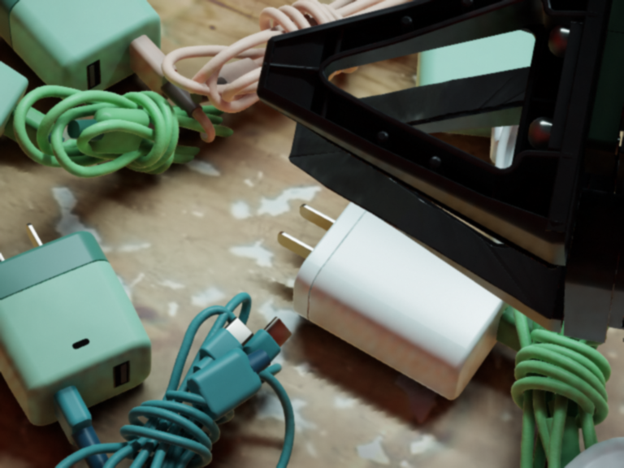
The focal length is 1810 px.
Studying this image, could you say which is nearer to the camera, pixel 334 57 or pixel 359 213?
pixel 334 57

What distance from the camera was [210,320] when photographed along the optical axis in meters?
0.57

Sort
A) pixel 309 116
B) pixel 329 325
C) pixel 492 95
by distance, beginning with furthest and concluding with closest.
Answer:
pixel 329 325, pixel 492 95, pixel 309 116

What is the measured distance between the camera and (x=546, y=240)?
366 mm

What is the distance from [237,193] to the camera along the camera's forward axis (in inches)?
23.56

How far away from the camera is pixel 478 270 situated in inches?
17.27

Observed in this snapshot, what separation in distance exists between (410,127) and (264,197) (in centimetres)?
21.6

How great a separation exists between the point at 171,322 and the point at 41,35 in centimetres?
10.9

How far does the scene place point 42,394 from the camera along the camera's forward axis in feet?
1.72

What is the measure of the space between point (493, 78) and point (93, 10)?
20.0 centimetres

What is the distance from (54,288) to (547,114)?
0.20m

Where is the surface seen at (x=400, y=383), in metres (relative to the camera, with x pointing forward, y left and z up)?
(0.558, -0.027, -0.046)

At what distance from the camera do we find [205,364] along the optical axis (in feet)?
1.72

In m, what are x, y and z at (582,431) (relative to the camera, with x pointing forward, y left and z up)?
(0.516, -0.077, -0.056)

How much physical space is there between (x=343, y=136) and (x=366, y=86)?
23.9 centimetres

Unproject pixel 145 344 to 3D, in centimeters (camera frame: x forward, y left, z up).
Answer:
(53.4, 4.9, -3.3)

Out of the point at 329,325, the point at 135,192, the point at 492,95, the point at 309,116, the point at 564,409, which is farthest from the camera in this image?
the point at 135,192

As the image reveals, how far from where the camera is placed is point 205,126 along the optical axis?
1.969ft

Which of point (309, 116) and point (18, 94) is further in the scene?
point (18, 94)

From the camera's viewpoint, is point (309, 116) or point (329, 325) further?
point (329, 325)

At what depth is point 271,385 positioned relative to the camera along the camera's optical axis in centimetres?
53.4

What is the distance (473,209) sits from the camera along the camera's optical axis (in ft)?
1.24

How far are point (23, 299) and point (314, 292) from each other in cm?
8.7
